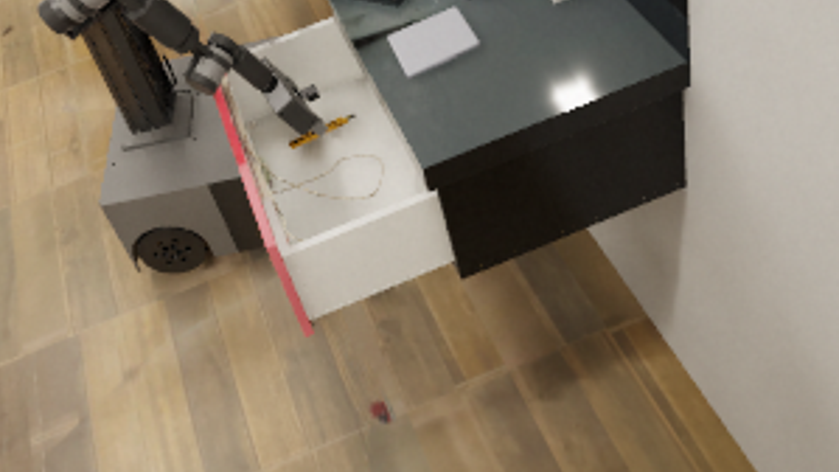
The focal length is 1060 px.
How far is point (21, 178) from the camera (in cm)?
332.8
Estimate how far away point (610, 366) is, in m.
2.353
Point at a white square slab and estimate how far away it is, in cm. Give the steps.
Position in the image: (453, 32)
Edge pixels: (398, 57), (467, 25)
Size in pixels = √((467 - 398)² + (57 - 25)²) = 76 px
Physical size ≈ 13.5 cm
Depth = focal length · physical size / size in pixels = 1060 · 13.5 / 76 = 188.3 cm
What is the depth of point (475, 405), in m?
2.360
